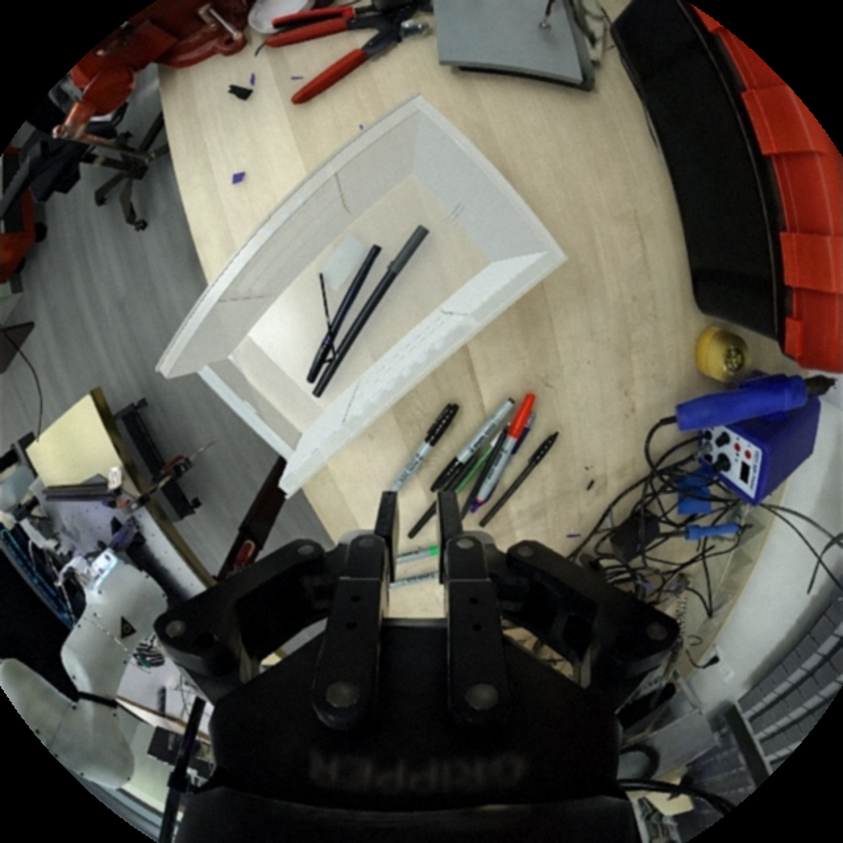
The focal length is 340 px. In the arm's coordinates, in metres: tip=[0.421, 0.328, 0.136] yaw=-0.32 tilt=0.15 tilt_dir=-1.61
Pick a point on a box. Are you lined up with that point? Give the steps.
Box: at (419, 156)
Spot straight below the gripper: (410, 381)
Error right in the image ≈ 0.006 m
Error up in the image ≈ 0.203 m
Image right, in the arm's axes = (cos(yaw), sin(yaw)) = (cos(-0.32), sin(-0.32)) = (0.949, -0.315)
Image up, in the arm's axes = (-sin(yaw), cos(yaw)) = (0.315, 0.949)
Move = error right × image right + error up × image up = 0.006 × (0.949, -0.315) + 0.203 × (0.315, 0.949) = (0.070, 0.191) m
New position = tip + move = (0.421, 0.328) + (0.070, 0.191) = (0.491, 0.519) m
Distance to move = √(0.070² + 0.191²) = 0.203 m
Lined up (within 0.02 m)? 0.203 ≥ 0.02, so no
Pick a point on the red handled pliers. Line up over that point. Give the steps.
Red handled pliers: at (358, 57)
Spot straight below the gripper: (410, 381)
Error right in the image ≈ -0.053 m
Error up in the image ≈ 0.346 m
Image right, in the arm's axes = (cos(yaw), sin(yaw)) = (cos(-0.32), sin(-0.32)) = (0.949, -0.315)
Image up, in the arm's axes = (-sin(yaw), cos(yaw)) = (0.315, 0.949)
Move = error right × image right + error up × image up = -0.053 × (0.949, -0.315) + 0.346 × (0.315, 0.949) = (0.059, 0.345) m
New position = tip + move = (0.421, 0.328) + (0.059, 0.345) = (0.480, 0.673) m
Distance to move = √(0.059² + 0.345²) = 0.350 m
Lined up already (within 0.02 m)? 0.350 ≥ 0.02, so no
